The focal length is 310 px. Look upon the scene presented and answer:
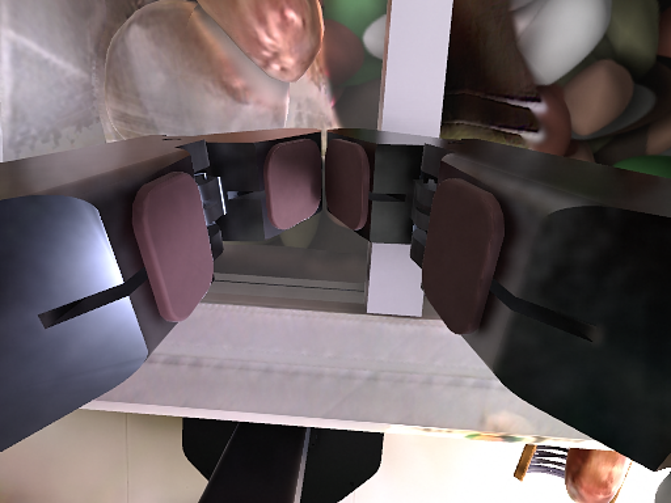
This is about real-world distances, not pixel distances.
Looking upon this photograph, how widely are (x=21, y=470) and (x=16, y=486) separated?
67 mm

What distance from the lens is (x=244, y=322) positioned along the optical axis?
15.4 centimetres

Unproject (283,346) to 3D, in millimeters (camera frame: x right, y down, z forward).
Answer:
(-26, 47, 155)

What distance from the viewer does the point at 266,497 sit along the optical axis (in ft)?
1.533

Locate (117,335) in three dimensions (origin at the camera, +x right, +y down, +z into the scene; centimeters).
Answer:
(-3.8, 1.5, 5.4)

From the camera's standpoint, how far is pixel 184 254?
0.216ft

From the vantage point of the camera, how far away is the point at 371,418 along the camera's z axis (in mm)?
154

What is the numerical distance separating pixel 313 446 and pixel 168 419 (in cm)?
60.2

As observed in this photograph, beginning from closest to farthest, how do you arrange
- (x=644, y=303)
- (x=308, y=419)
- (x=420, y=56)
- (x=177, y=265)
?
(x=644, y=303) < (x=177, y=265) < (x=420, y=56) < (x=308, y=419)

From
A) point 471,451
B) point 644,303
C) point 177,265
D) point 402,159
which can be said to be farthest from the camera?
point 471,451

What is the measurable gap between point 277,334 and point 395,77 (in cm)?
13.1

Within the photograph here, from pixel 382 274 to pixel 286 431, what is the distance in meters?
0.590

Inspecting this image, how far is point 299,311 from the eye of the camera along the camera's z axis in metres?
0.153

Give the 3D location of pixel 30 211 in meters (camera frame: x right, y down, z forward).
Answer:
(-0.040, -0.005, 0.041)

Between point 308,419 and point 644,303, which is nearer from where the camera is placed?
point 644,303

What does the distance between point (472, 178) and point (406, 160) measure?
0.039m

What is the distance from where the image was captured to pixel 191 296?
70 millimetres

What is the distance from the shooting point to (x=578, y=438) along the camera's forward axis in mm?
152

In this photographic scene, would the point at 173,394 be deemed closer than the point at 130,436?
Yes

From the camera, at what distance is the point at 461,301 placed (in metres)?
0.060

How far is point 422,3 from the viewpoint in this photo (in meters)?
0.134

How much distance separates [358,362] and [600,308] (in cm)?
12.5

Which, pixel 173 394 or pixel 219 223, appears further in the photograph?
pixel 173 394
